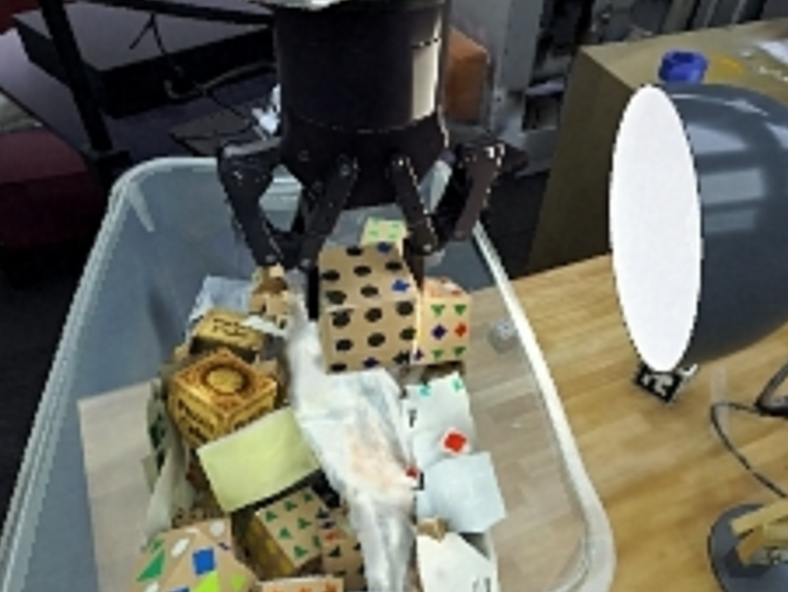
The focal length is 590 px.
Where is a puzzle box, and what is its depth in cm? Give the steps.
Location: (218, 397)
Opposite edges: (168, 409), (256, 371)
Size in pixels = √((256 - 168)² + (409 - 371)²) = 96 px
True size ≈ 7.5 cm
Distance = focal length × true size / size in pixels = 590 × 7.5 / 96 = 46.1 cm
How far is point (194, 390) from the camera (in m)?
0.45
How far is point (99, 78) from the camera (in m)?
1.05
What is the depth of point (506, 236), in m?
2.25
